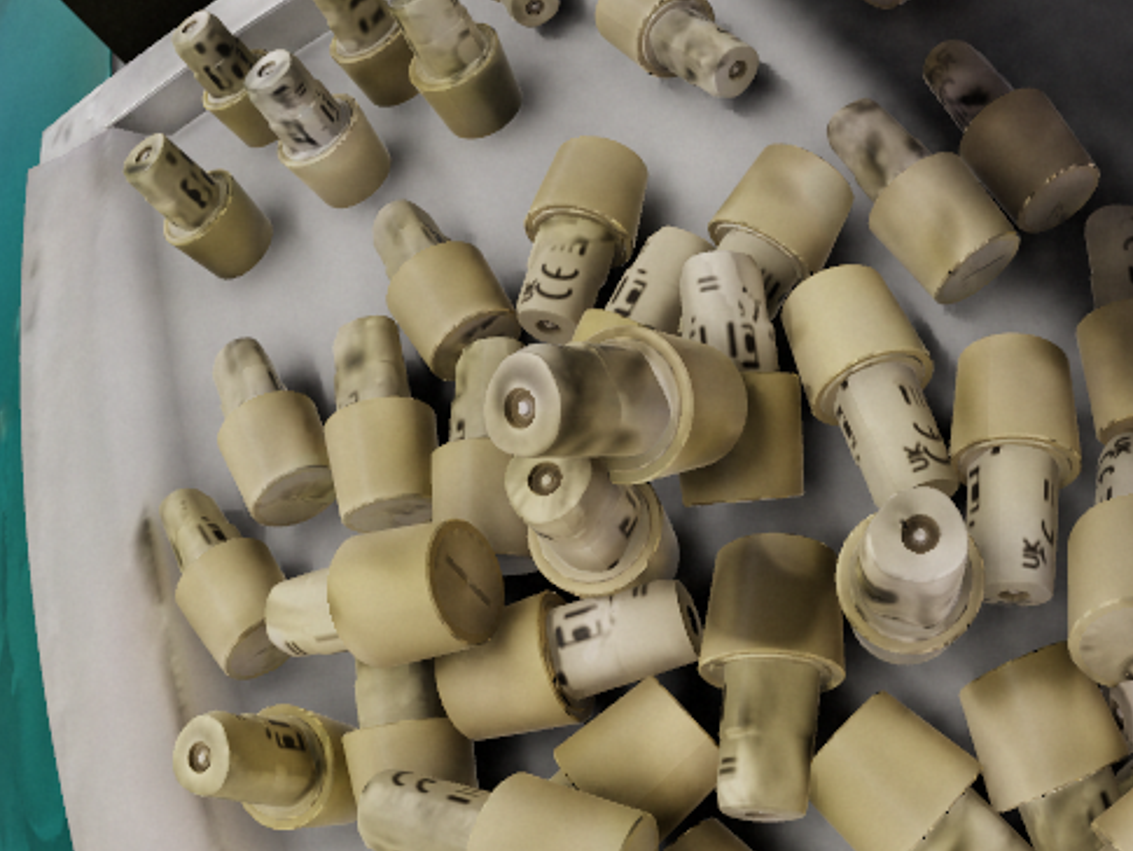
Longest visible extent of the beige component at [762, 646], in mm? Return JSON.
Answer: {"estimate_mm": 41}
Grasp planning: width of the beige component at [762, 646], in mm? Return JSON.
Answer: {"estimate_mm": 21}
